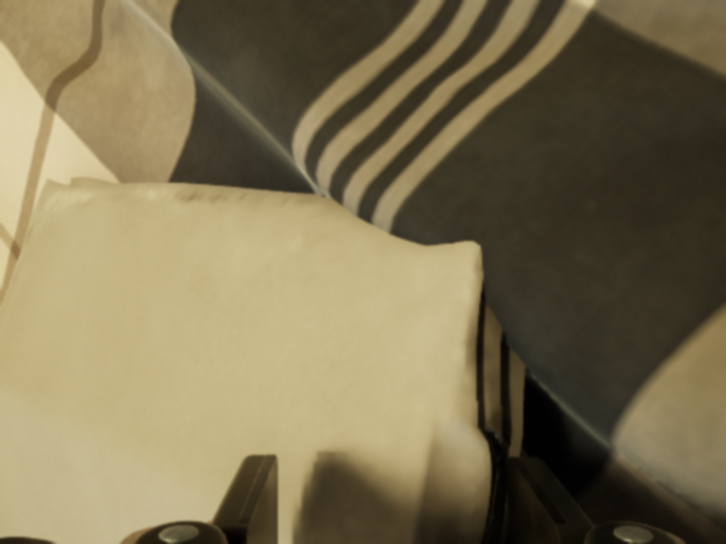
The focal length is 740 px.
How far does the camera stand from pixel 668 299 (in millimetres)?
123

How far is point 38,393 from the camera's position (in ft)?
0.742

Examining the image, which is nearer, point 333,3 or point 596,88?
point 596,88

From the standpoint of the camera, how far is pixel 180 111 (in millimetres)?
250

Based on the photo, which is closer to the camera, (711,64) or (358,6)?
(711,64)

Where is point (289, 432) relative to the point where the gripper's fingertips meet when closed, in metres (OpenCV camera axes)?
(-0.021, -0.011, 0.015)

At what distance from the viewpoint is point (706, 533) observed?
133 millimetres

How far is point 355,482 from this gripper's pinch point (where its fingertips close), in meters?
0.009

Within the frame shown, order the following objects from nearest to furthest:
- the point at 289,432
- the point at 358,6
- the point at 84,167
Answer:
the point at 289,432, the point at 358,6, the point at 84,167

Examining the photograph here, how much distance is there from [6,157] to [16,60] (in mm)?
42

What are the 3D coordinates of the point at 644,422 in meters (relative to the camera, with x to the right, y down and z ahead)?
(0.047, 0.025, 0.123)

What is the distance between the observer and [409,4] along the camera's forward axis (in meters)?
0.176

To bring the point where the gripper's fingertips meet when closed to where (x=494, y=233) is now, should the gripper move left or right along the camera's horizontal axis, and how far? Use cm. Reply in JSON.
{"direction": "right", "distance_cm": 2.0}

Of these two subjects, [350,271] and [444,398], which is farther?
[350,271]

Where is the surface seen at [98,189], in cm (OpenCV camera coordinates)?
(-8.9, -2.8, 24.9)

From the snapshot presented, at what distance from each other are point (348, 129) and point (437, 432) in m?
0.075

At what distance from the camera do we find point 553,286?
0.135m

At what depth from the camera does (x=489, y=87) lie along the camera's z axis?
156mm

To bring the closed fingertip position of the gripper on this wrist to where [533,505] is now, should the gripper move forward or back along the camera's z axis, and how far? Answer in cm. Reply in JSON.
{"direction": "back", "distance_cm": 2.4}

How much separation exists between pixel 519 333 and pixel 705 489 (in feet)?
0.133

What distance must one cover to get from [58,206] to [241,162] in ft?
0.249

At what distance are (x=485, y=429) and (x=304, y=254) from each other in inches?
2.44

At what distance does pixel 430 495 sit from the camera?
0.445ft

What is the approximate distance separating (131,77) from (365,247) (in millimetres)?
151

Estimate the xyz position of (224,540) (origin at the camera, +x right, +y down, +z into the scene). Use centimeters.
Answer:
(-1.7, 3.4, 9.3)

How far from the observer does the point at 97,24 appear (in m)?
0.284

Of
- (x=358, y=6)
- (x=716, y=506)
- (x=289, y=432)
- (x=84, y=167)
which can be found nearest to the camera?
(x=716, y=506)
